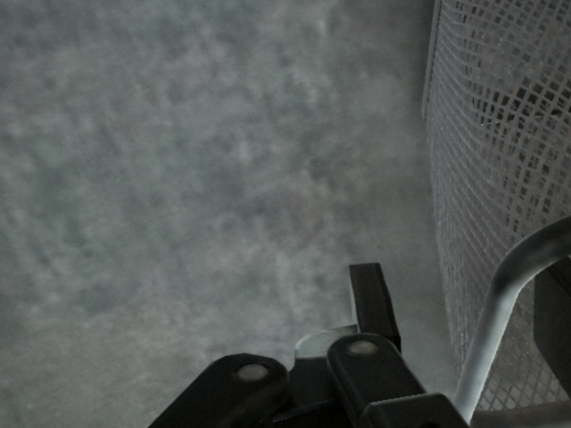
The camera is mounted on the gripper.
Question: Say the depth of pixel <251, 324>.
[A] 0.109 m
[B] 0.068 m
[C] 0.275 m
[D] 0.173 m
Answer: [C] 0.275 m

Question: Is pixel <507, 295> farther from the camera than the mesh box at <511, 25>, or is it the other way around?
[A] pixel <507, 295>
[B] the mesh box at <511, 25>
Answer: [B] the mesh box at <511, 25>

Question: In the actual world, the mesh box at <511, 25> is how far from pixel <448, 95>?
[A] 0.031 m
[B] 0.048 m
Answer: [A] 0.031 m

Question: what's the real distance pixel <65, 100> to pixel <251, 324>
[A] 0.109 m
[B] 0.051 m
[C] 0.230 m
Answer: [A] 0.109 m

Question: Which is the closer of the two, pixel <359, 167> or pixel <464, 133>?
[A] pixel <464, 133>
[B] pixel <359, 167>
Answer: [A] pixel <464, 133>

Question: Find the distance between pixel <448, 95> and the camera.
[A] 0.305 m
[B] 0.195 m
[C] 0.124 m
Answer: [B] 0.195 m

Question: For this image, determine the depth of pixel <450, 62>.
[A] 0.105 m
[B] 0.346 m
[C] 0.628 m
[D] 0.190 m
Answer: [D] 0.190 m

